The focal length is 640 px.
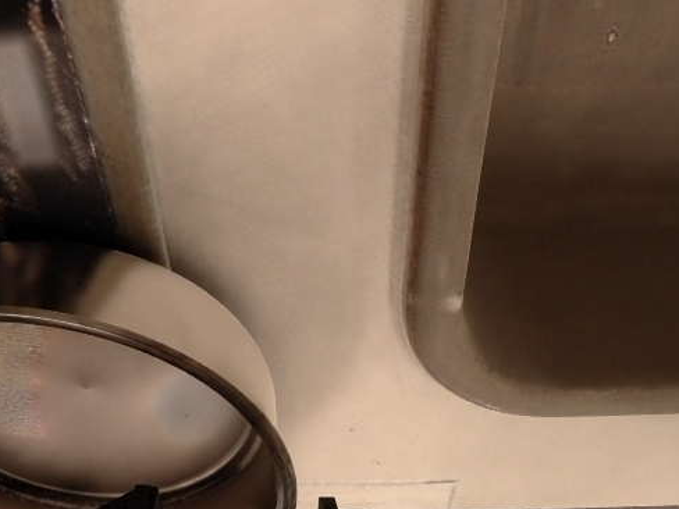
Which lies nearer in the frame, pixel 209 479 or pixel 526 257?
pixel 209 479

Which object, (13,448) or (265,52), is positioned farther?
(13,448)

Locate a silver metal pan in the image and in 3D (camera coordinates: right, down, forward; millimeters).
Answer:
(54, 366), at (-65, 26, 140)

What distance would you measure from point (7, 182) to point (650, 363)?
0.15m

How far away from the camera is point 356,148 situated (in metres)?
0.12

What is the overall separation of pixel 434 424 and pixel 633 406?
0.158 ft

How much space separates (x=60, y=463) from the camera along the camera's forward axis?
0.523ft

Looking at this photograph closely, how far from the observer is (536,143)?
19.7cm

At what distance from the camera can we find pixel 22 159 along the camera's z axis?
0.11m

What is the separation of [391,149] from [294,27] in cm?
2.9

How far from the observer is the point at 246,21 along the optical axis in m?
0.11

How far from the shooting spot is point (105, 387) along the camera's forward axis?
0.14 m

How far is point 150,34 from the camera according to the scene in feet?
0.35

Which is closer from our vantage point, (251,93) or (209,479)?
(251,93)

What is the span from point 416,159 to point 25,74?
0.07 metres

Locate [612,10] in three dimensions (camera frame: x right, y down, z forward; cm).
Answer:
(7.1, -6.4, 17.6)

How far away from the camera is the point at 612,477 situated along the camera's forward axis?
189 millimetres

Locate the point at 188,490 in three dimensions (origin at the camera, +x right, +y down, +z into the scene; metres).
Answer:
(-0.041, 0.063, 0.167)
